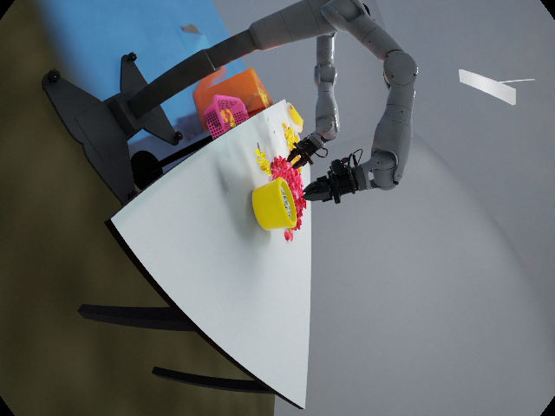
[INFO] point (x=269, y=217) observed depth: 64.6 centimetres.
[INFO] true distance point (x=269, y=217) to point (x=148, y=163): 93.2 centimetres.
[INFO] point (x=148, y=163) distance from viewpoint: 116.9 centimetres.
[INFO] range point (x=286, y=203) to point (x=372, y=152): 30.4 centimetres.
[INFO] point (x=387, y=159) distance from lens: 58.1 centimetres.
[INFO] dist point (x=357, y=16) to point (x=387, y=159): 48.4 centimetres.
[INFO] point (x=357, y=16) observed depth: 53.2 centimetres.
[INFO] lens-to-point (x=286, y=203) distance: 71.1 centimetres.
